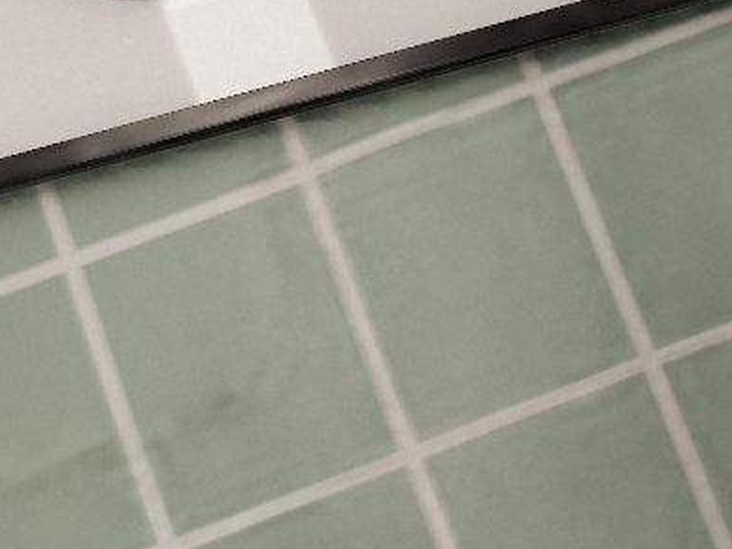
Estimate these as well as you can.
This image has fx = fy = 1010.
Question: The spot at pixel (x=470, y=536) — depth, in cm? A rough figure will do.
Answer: Looks like 15 centimetres.

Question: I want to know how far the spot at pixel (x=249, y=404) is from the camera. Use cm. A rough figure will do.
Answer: Its depth is about 16 centimetres.

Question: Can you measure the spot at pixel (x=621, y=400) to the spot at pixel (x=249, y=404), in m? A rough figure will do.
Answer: Roughly 0.06 metres in a straight line.

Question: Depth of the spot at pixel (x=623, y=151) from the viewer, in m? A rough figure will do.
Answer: 0.15 metres from the camera.

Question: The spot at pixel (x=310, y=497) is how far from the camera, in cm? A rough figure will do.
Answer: Its depth is about 15 centimetres.

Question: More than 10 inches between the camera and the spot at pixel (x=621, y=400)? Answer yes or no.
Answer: no

